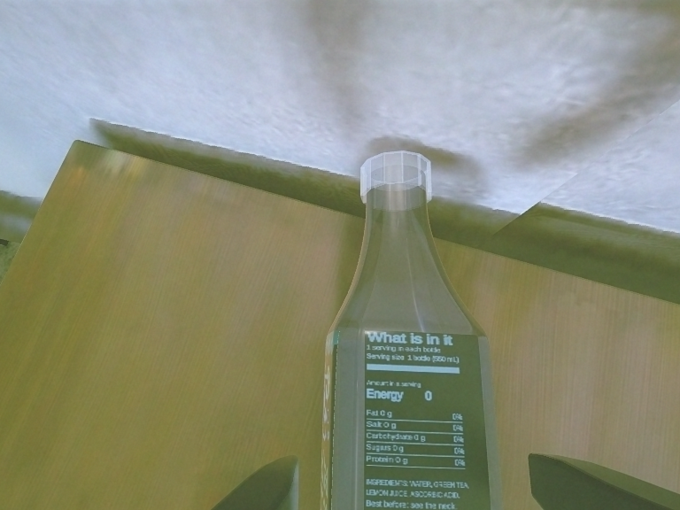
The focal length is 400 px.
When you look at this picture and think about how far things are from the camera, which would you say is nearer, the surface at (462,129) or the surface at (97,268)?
surface at (462,129)
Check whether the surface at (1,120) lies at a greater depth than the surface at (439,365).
Yes
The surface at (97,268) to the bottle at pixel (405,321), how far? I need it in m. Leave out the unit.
0.173
